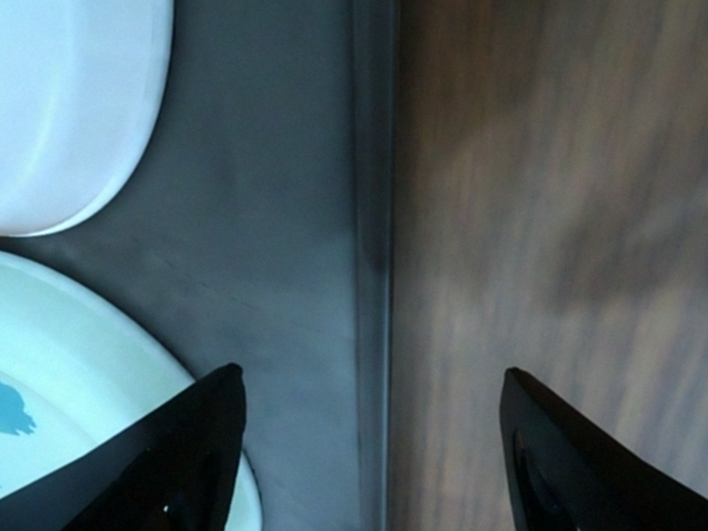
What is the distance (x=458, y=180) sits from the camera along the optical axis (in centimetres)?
10.2

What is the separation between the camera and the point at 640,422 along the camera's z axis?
11.1 centimetres

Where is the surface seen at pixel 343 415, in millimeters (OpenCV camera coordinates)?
(-3, 47, 146)

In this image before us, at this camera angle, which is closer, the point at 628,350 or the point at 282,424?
the point at 628,350

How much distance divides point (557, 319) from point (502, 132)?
1.83 inches

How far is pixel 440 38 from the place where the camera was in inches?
3.58

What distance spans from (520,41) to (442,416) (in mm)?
100

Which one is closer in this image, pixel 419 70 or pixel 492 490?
pixel 419 70

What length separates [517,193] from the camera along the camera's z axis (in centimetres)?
9.8

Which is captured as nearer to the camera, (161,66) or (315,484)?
(161,66)

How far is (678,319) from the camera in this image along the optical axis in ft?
0.32

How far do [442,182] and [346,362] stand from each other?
61mm

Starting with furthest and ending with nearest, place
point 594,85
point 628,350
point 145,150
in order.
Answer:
point 145,150 → point 628,350 → point 594,85

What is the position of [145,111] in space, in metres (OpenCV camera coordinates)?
(-0.050, -0.038, 0.118)

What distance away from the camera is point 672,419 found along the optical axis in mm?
107

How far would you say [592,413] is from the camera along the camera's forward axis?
0.377 ft

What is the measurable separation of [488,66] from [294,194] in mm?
54

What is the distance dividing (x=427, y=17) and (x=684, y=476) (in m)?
0.13

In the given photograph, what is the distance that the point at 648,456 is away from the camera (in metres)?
0.11

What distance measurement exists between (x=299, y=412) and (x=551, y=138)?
112 millimetres

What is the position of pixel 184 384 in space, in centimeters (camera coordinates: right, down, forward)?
(-5.6, 4.0, 16.1)

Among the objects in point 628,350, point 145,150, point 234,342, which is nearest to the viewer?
point 628,350

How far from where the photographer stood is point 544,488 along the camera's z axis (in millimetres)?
75
